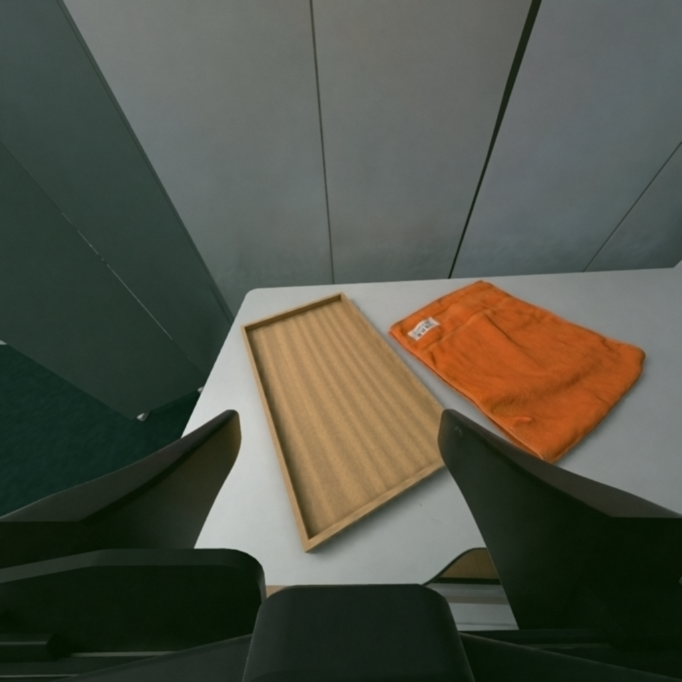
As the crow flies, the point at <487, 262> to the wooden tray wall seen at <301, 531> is 866 mm.
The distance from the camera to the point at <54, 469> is 1102 mm.
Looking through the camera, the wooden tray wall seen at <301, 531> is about 285 mm away.
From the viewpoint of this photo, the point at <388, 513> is 312 mm away.
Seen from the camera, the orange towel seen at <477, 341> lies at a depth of 491 mm.
